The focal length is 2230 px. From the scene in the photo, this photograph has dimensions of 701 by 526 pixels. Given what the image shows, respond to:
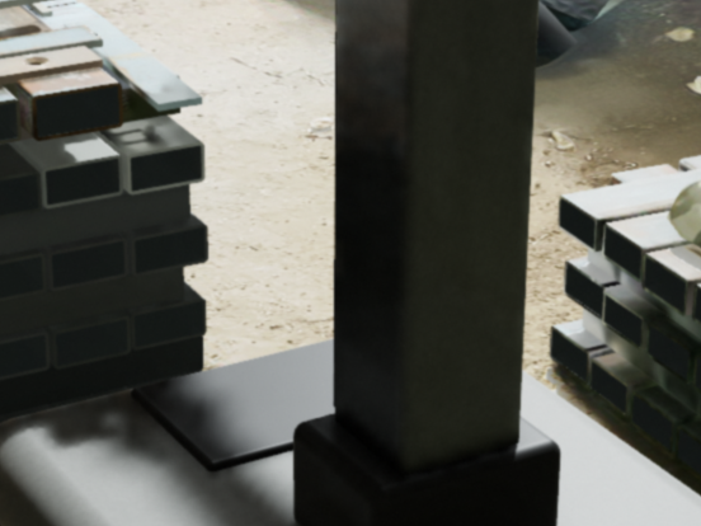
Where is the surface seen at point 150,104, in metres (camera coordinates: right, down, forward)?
(-0.173, -0.137, 1.930)

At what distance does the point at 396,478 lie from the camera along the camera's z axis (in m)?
1.563

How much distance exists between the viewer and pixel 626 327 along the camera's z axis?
2.197m

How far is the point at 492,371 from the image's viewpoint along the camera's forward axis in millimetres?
1572

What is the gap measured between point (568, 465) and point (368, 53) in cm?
43.2

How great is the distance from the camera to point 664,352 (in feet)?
7.043

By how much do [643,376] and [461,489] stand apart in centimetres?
65.1

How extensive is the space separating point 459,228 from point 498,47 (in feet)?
0.415

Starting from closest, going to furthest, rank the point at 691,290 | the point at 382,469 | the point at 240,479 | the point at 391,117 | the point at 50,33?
the point at 391,117
the point at 382,469
the point at 240,479
the point at 50,33
the point at 691,290

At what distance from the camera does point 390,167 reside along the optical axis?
1490mm

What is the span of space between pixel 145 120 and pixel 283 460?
0.355 m

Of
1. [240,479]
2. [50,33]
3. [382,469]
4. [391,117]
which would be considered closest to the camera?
[391,117]

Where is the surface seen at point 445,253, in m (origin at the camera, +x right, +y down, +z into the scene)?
(0.064, -0.006, 1.512)

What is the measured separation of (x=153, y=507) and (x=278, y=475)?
10.6 cm

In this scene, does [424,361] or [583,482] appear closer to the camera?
[424,361]

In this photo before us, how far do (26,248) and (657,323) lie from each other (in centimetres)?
62.9

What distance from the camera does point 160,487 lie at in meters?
1.717

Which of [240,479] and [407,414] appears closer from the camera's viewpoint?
[407,414]

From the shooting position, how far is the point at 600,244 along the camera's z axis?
218.1cm

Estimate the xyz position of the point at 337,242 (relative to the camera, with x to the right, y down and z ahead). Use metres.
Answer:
(-0.009, -0.015, 1.579)

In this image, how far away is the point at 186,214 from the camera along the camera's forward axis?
6.294ft

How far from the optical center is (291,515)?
1.681 meters

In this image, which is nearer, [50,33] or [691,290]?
[50,33]
